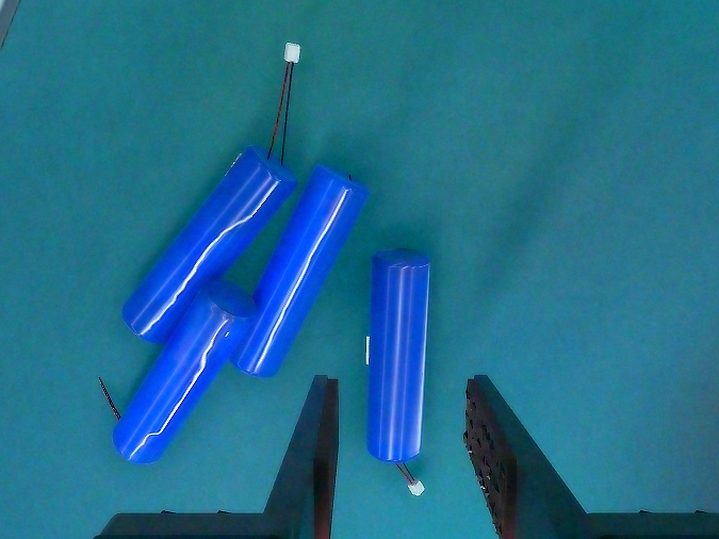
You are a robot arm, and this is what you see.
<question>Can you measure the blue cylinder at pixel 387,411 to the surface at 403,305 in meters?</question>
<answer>Approx. 0.036 m.</answer>
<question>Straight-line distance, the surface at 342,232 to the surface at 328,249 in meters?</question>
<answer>Approx. 0.006 m.</answer>
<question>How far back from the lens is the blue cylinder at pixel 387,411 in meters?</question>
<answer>Approx. 0.222 m.</answer>
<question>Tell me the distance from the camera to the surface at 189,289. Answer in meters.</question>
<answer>Approx. 0.211 m.</answer>
